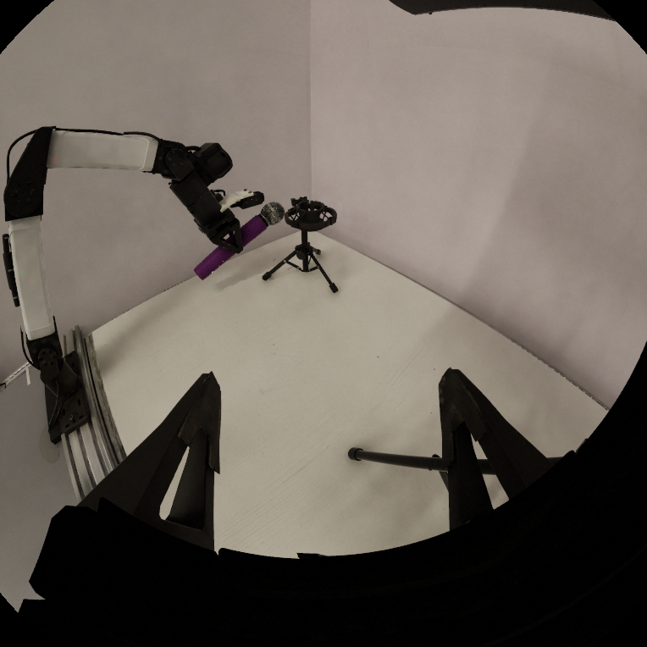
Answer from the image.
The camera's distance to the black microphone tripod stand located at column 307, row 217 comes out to 487 millimetres.
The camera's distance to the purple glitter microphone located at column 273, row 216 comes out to 585 millimetres.
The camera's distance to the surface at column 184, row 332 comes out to 553 millimetres.
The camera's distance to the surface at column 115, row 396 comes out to 430 millimetres.
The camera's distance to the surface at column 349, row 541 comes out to 290 millimetres.
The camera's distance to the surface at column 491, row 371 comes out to 482 millimetres.
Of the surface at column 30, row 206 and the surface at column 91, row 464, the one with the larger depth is the surface at column 91, row 464.
